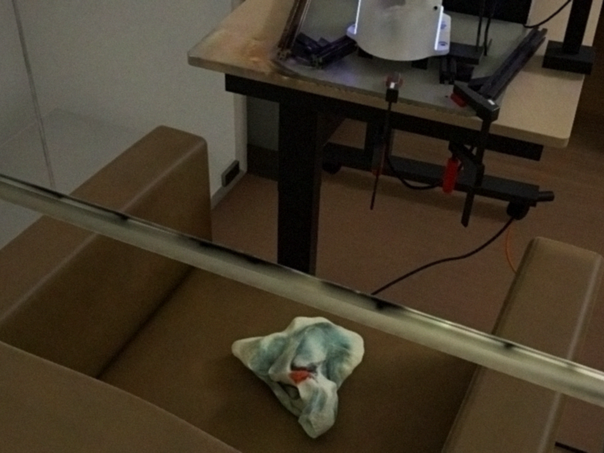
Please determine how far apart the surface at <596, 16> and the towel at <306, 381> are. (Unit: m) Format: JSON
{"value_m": 1.0}
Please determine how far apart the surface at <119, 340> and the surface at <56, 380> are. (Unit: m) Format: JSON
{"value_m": 0.6}
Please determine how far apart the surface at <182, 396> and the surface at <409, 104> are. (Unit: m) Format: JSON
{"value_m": 0.6}
